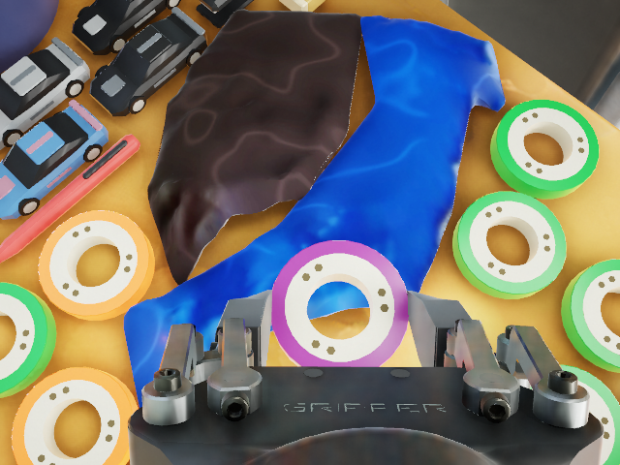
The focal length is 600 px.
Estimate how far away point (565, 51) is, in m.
0.39
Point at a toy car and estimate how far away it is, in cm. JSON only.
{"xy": [157, 67], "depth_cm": 31.6}
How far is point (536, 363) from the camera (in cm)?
12.9
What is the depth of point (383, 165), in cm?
29.4
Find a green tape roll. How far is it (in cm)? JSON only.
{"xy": [512, 204], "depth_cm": 29.7}
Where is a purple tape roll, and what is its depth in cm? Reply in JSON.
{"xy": [287, 295], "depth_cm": 22.7}
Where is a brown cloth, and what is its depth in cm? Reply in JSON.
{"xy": [237, 148], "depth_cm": 29.2}
